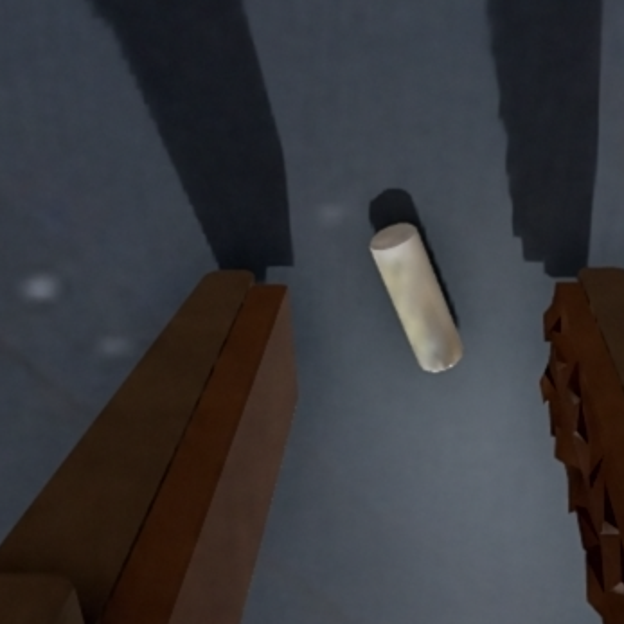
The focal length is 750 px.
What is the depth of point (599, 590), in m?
0.046
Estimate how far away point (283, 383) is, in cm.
6.3
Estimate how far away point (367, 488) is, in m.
0.088
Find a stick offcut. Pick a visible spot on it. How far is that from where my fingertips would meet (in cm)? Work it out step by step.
Where the fingertips would meet: at (416, 340), depth ~ 6.8 cm
Stick offcut: at (410, 288), depth ~ 7.1 cm
Forward = object depth - fingertip depth = 7.1 - 6.8 = 0.3 cm
Right of the fingertips ~ -0.1 cm
Down from the fingertips ~ -0.4 cm
Total distance = sqrt(forward**2 + right**2 + down**2) = sqrt(0.3**2 + (-0.1)**2 + (-0.4)**2) = 0.5 cm
